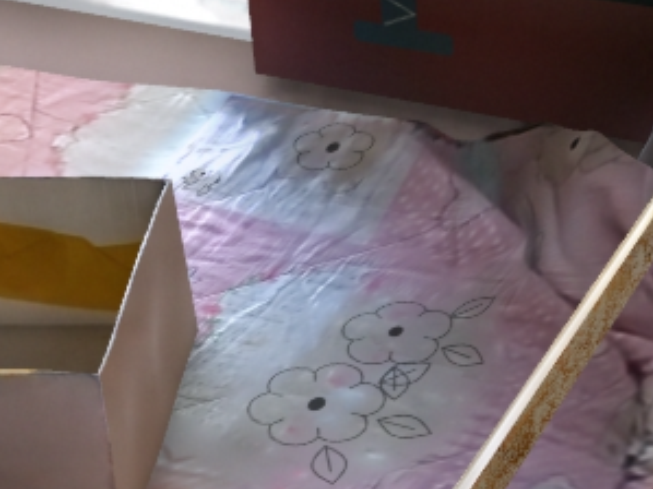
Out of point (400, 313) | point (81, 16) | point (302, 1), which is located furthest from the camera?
point (81, 16)

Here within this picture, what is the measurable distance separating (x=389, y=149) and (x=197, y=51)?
0.317 meters

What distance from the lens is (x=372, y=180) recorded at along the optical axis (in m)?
1.473

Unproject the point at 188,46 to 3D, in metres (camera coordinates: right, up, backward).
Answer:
(-0.131, 0.189, -1.752)

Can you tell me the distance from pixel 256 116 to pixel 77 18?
341 millimetres

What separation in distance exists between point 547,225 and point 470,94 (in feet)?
0.846

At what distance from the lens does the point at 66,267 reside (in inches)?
51.63

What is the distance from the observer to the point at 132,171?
151.8 cm

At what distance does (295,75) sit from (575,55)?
27.6 cm

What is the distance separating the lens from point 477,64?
154.6 centimetres

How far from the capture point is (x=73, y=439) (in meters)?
1.103

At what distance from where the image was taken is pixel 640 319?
123.1cm

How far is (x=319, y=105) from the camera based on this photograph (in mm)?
1631

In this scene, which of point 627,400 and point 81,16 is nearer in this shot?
point 627,400

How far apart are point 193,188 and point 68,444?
1.377 ft

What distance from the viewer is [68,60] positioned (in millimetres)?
1745

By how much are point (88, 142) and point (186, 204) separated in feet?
0.456

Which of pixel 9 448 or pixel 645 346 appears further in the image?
pixel 645 346

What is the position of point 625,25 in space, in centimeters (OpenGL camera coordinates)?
(24.1, 17.7, -145.9)

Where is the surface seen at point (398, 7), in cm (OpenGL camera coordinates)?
(6.1, 20.2, -155.5)

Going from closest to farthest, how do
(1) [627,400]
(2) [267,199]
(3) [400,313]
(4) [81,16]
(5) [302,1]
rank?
(1) [627,400], (3) [400,313], (2) [267,199], (5) [302,1], (4) [81,16]

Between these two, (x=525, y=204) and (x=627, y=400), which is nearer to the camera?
(x=627, y=400)

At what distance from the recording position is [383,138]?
4.972ft
